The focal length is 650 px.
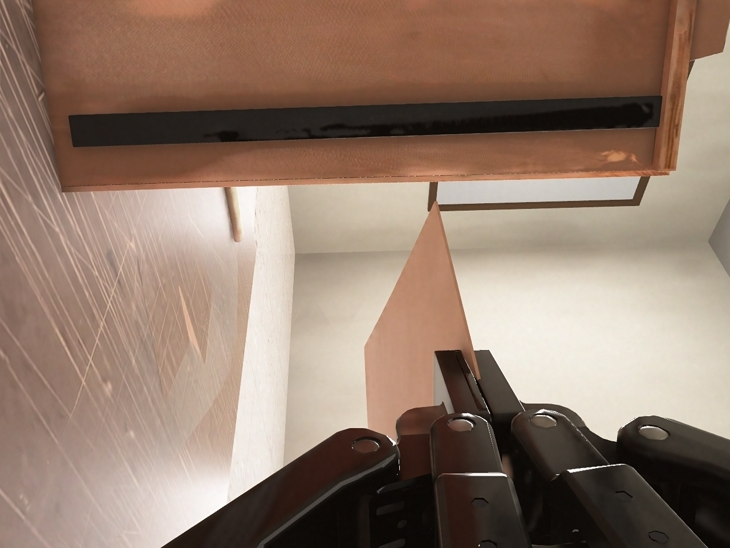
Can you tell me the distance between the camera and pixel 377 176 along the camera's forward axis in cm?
63.9

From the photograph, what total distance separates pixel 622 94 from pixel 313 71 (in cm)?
29.6

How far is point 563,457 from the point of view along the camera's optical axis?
0.358 ft

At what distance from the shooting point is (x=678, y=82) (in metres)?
0.61

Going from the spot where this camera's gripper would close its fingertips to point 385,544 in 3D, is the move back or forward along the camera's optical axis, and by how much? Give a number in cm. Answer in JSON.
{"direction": "back", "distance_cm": 5.4}

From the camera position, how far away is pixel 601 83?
61.7 centimetres

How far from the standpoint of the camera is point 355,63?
0.61m

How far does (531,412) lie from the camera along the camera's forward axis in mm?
125

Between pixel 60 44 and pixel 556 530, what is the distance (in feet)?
2.09

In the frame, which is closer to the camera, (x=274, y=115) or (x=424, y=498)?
(x=424, y=498)

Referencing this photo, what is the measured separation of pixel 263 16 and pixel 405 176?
199 millimetres

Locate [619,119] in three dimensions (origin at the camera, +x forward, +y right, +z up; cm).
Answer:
(62.0, 24.4, 14.8)

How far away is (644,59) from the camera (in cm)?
61.1

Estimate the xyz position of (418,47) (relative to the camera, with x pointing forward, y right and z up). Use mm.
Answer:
(603, 50, 211)

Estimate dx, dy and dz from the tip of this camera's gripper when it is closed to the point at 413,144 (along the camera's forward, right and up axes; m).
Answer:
(0.462, 0.022, 0.155)

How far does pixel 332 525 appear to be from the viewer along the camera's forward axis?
0.401 feet

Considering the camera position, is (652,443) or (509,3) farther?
(509,3)

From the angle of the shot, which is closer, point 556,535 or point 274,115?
point 556,535

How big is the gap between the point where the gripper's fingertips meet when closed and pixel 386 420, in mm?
284

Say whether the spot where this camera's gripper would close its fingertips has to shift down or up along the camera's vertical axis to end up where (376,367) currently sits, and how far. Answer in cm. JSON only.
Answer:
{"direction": "down", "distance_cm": 5.1}

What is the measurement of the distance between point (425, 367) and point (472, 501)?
14.3 cm

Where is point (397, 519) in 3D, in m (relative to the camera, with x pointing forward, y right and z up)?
(0.114, 0.006, -0.043)

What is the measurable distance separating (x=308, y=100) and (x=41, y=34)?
25.1 cm

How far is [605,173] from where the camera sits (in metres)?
0.64

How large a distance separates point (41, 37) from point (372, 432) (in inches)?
24.18

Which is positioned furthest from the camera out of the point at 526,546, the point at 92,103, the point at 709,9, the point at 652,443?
the point at 92,103

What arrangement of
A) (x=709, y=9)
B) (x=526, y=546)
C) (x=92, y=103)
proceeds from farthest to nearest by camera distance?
1. (x=92, y=103)
2. (x=709, y=9)
3. (x=526, y=546)
